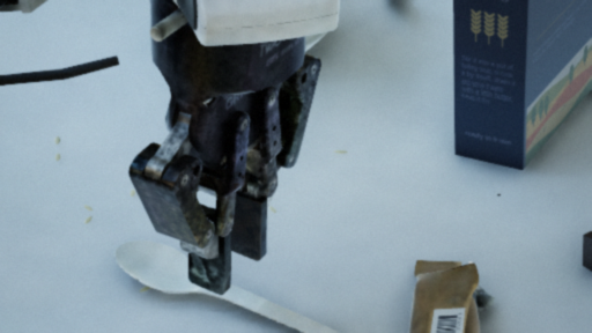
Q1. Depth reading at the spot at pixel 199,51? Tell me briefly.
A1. 1.12 metres.

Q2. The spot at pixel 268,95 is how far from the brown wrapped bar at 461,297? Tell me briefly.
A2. About 0.15 metres, straight-line.

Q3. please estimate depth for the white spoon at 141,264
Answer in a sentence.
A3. The white spoon at 141,264 sits about 1.28 metres away.

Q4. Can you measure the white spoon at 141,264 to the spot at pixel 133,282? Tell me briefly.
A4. 0.01 metres

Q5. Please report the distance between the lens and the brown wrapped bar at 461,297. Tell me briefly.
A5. Depth: 1.21 metres.

